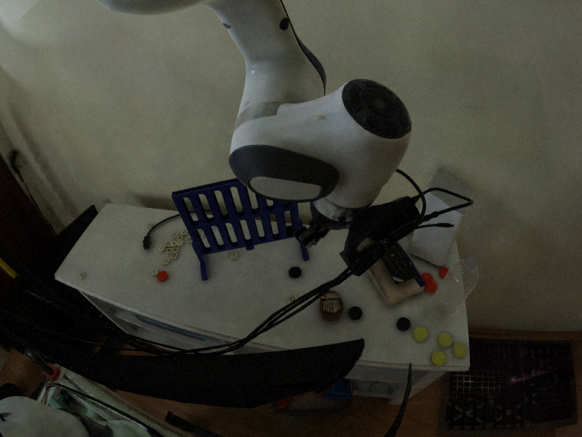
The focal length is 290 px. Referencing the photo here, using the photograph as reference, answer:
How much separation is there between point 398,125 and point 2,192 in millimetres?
1947

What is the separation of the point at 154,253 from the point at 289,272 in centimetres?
40.7

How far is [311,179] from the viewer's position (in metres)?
0.26

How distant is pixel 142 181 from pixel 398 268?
897 mm

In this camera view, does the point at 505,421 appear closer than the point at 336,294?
No

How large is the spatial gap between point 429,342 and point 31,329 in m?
1.56

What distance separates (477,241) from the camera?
73.5cm

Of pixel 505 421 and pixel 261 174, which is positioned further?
pixel 505 421

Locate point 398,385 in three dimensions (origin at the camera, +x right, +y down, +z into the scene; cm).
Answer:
(37.7, 58.1, 86.0)

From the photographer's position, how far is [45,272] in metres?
0.94

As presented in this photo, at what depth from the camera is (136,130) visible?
798 millimetres

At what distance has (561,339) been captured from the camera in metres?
0.92

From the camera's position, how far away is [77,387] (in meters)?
0.38

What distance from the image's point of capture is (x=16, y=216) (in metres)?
1.20

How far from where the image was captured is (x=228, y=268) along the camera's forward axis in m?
0.73

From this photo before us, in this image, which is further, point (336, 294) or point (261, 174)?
point (336, 294)

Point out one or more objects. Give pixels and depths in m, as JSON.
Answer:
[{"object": "brown kalimba", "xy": [330, 300], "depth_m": 0.616}, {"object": "clear plastic bottle", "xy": [464, 280], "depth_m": 0.450}, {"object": "black remote", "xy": [392, 262], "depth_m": 0.634}, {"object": "blue game board", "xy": [248, 212], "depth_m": 0.635}]

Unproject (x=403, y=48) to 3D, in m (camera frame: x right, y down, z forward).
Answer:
(0.213, -0.322, 0.460)
